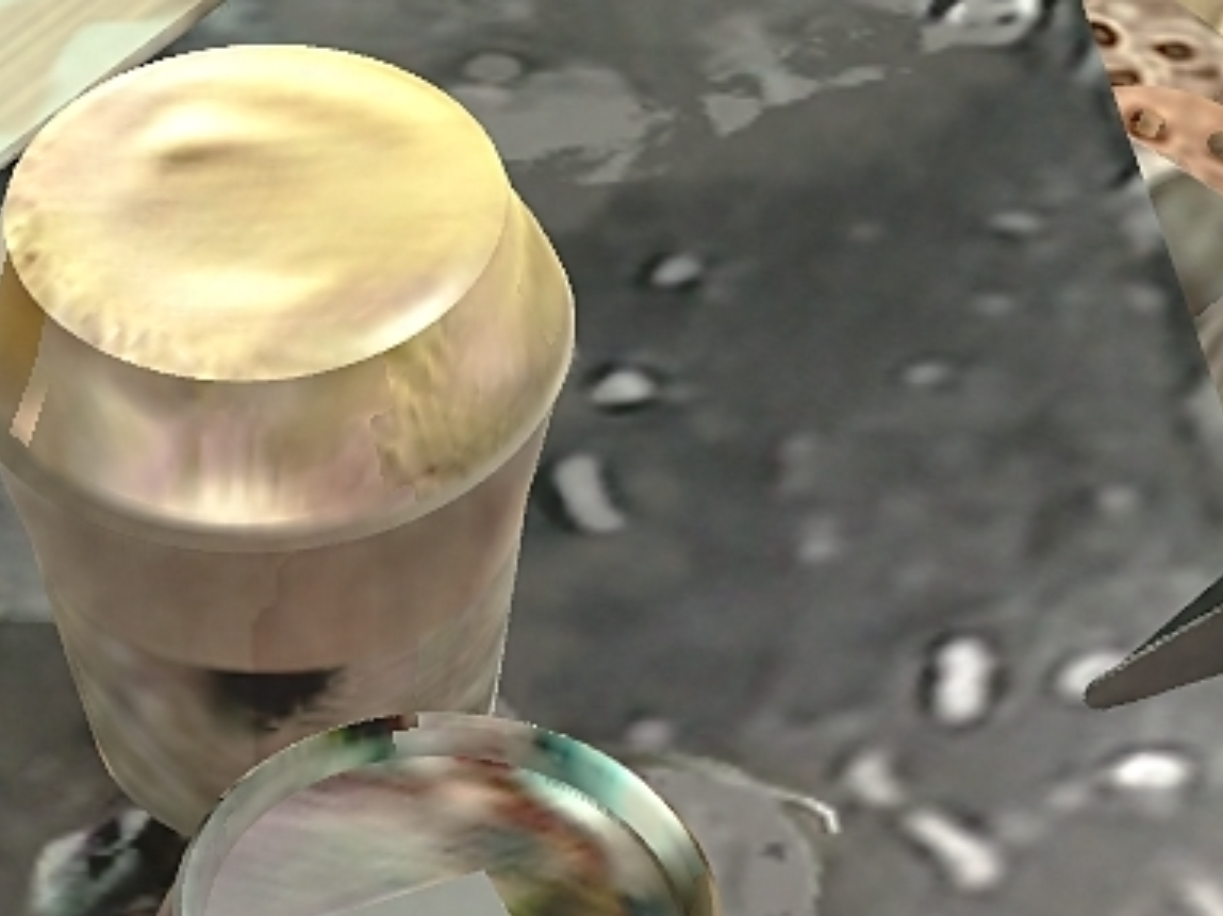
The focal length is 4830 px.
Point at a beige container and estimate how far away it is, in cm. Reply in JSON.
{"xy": [215, 521], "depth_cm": 58.6}
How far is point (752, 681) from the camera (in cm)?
68.1
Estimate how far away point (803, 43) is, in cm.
76.9
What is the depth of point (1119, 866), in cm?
66.1
